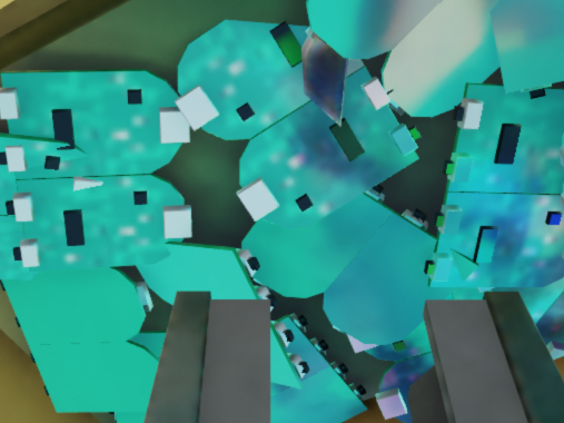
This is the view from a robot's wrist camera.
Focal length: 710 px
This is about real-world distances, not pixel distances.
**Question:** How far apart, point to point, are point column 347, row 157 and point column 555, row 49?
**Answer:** ~0.048 m.

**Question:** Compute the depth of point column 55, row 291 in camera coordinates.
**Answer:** ~0.185 m.

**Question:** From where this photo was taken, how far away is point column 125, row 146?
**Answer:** ~0.158 m.

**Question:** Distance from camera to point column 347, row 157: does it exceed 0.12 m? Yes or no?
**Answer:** Yes.

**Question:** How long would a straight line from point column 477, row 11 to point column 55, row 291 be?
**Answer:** ~0.123 m.

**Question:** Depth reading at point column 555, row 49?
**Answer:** ~0.146 m.

